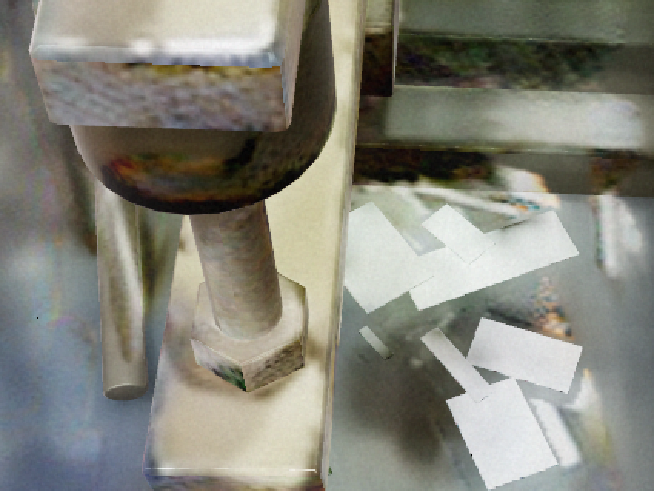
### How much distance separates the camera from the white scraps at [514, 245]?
26.9 centimetres

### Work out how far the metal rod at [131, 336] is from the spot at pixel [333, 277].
6.3 centimetres

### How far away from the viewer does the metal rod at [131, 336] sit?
25.5 centimetres

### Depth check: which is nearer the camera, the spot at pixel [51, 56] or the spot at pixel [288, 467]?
the spot at pixel [51, 56]

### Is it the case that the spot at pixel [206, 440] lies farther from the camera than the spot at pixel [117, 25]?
yes

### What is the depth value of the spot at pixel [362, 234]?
27.1 centimetres

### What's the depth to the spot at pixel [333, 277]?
20.4 centimetres

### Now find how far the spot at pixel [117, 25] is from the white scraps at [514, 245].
15.5 centimetres

